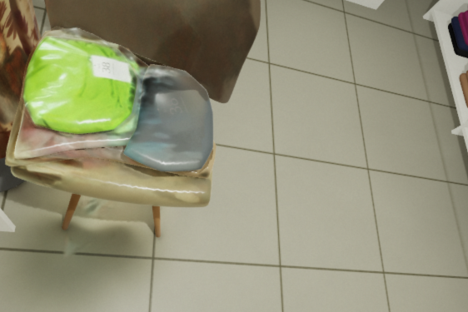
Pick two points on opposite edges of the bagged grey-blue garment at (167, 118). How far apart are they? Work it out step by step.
Real size ≈ 14.8 cm
Edge pixels: (139, 111), (213, 131)
Size in the image = √((213 - 139)² + (131 - 111)²) = 77 px
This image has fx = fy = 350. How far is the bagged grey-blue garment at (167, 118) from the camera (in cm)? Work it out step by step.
Depth = focal length · real size / size in the image = 350 · 14.8 / 77 = 67.3 cm
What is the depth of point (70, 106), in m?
0.602
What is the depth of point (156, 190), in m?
0.702
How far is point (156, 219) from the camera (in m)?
1.080
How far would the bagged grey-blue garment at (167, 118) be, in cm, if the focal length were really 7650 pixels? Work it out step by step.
Depth = focal length · real size / size in the image = 7650 · 14.8 / 77 = 1470.4 cm
